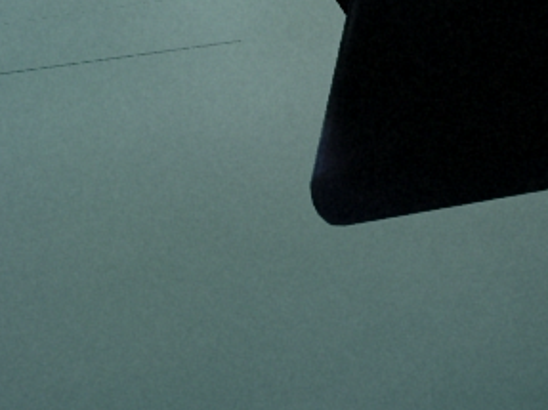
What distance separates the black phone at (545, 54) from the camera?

126 millimetres.

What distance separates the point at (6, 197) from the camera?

531 millimetres.

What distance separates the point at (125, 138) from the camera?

555 millimetres.

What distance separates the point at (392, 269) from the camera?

366 millimetres.

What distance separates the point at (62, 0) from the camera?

863 millimetres.

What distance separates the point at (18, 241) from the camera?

483 millimetres.

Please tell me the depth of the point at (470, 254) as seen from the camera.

357 millimetres.

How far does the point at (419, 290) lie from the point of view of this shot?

349 millimetres.

